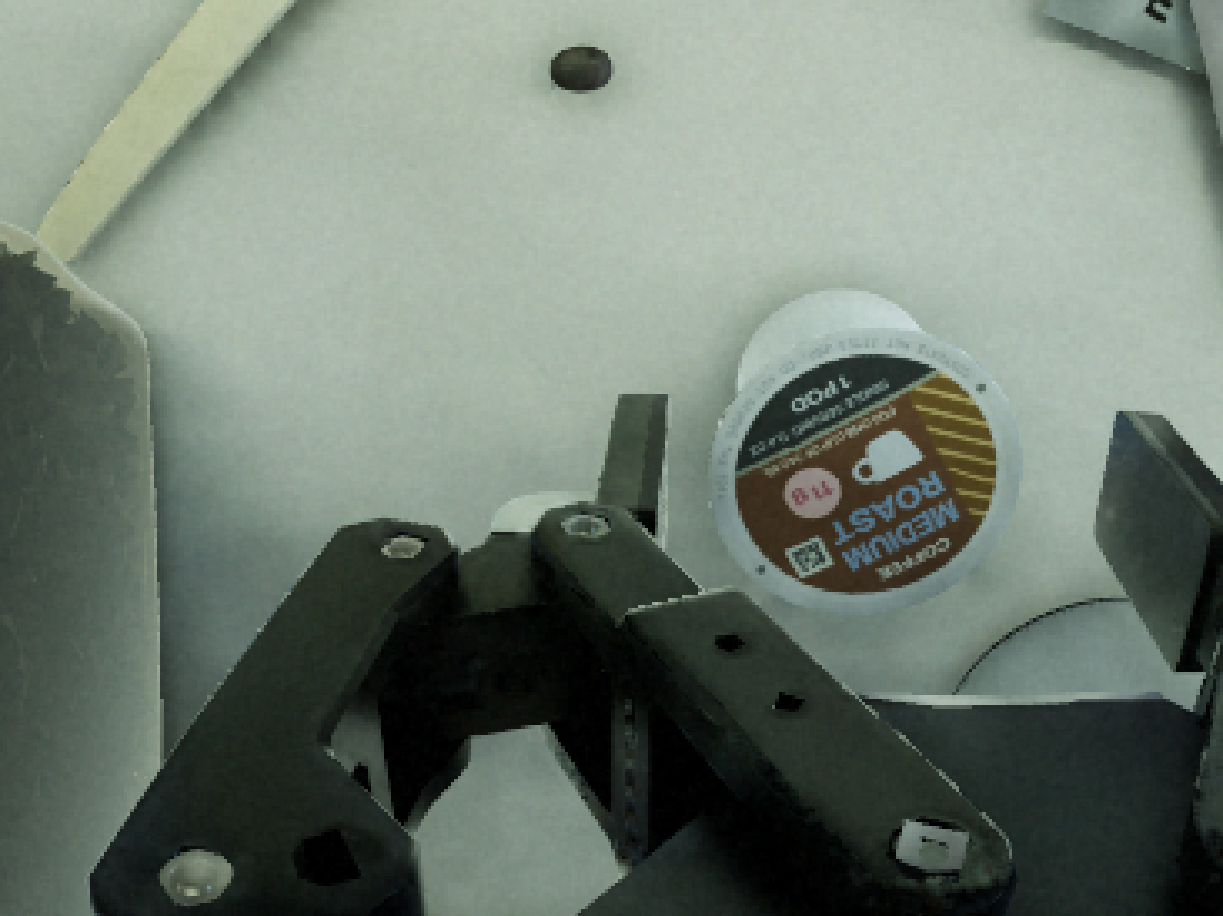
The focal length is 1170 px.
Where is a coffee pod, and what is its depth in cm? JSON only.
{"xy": [843, 463], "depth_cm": 18.2}
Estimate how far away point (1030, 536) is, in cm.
23.8
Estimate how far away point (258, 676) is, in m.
0.090
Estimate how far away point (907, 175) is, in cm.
21.3
